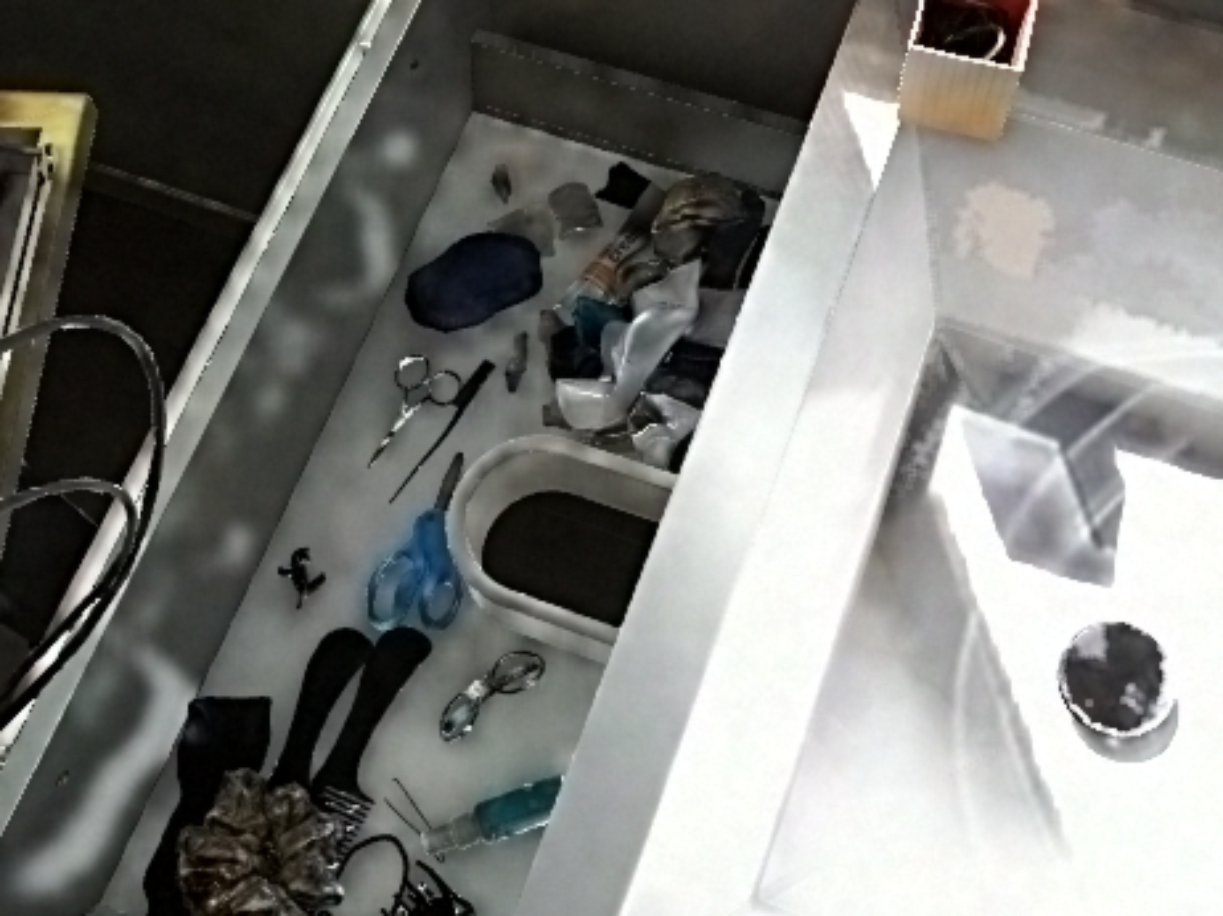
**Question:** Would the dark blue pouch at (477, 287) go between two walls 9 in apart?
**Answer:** yes

